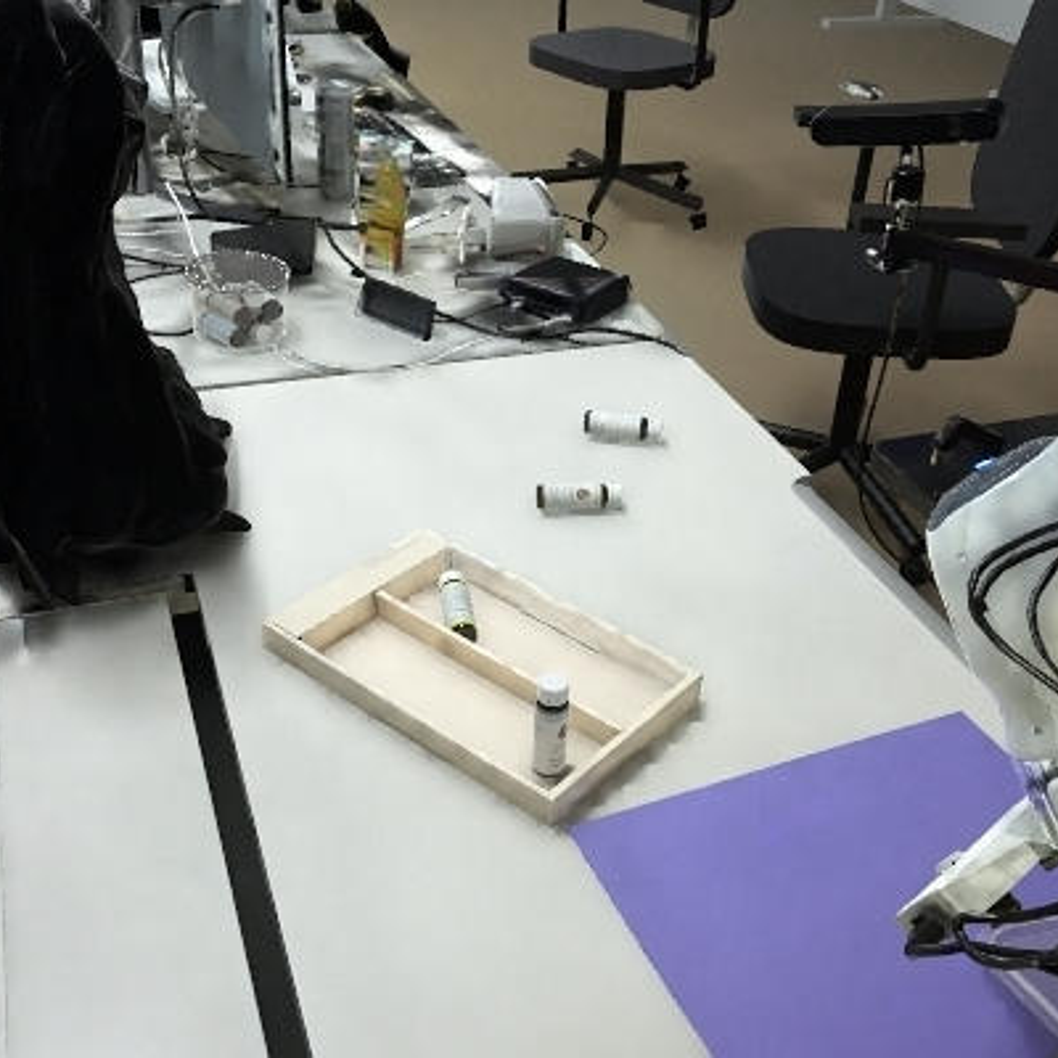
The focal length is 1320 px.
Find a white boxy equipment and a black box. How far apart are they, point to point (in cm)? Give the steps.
White boxy equipment: pixel (530, 231), depth: about 169.7 cm
Black box: pixel (546, 279), depth: about 159.1 cm
Offset across the image: about 8.4 cm
Depth offset = 169.7 - 159.1 = 10.6 cm
Distance = sqrt(offset across the image^2 + depth offset^2) = sqrt(8.4^2 + 10.6^2) = 13.5 cm
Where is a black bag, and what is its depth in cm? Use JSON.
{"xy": [6, 231], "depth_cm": 89.3}
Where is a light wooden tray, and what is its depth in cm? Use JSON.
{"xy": [382, 638], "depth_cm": 103.9}
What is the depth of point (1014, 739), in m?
0.62
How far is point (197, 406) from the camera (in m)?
1.15
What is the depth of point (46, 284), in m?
0.93
